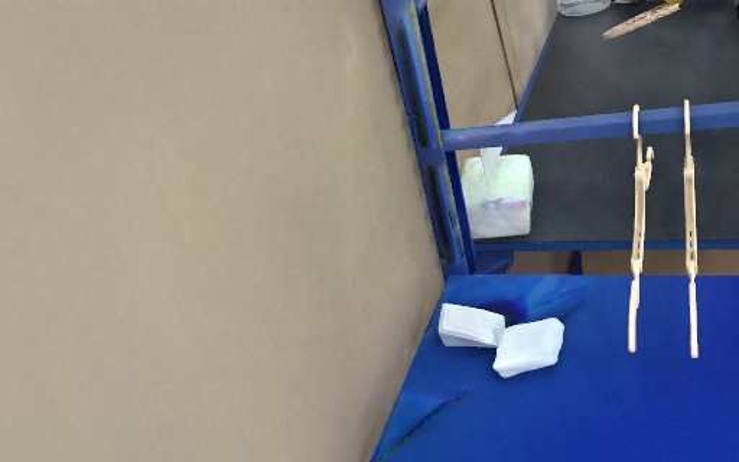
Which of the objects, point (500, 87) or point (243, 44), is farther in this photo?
point (500, 87)

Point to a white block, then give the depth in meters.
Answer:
[459,322], 0.743 meters

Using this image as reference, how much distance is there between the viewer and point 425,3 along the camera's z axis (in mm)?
720

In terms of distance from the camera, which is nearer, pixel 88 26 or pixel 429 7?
pixel 88 26

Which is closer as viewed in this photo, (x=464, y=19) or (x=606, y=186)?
(x=606, y=186)

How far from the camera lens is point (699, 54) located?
4.121ft

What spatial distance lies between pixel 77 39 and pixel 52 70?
0.025m

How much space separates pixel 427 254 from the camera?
0.841 meters

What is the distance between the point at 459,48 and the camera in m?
1.056

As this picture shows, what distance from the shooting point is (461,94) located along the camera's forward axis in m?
1.044

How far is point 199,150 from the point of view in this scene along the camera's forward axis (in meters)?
0.456

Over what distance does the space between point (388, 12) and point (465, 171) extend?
0.308 m

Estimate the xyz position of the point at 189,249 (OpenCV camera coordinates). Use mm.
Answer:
(-113, 11, 444)

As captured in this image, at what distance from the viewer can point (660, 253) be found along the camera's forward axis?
4.774 ft

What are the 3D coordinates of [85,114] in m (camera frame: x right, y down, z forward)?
(-0.150, -0.062, 0.374)

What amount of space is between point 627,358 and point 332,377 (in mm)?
287

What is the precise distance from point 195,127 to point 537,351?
40.2 cm

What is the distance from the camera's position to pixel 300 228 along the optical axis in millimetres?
569
